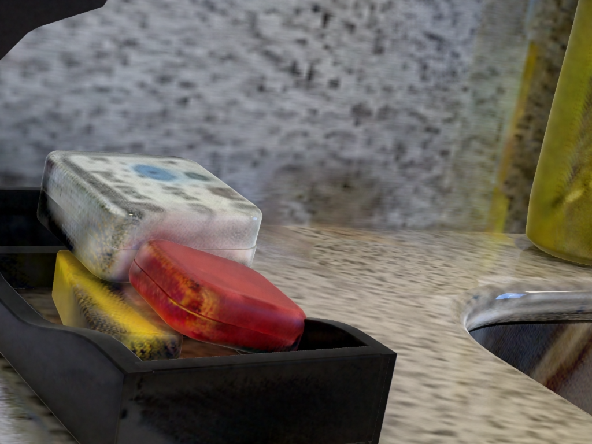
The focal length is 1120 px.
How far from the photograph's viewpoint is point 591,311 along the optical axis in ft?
1.826

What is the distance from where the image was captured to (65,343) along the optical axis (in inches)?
11.91

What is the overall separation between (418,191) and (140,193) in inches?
9.99

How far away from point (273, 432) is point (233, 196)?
0.381 ft

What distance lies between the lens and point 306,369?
303 mm

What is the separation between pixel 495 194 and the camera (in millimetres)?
626

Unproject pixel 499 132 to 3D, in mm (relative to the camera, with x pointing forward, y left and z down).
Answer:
(615, -111, -49)

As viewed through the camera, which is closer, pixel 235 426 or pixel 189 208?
pixel 235 426

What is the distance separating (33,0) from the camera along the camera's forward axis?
3.80 inches

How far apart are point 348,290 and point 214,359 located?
19.0 centimetres

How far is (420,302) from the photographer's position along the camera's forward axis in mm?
476

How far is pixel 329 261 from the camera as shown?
516 mm

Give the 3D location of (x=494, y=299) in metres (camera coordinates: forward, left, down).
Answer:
(0.518, -0.091, 0.036)

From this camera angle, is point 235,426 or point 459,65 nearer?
point 235,426

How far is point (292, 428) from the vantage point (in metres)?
0.307

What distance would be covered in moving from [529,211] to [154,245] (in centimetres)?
31.0

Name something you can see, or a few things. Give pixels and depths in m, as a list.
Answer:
- small red case (214, 303): 0.327 m

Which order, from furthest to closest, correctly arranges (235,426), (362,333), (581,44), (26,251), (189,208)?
(581,44) > (26,251) > (189,208) > (362,333) > (235,426)
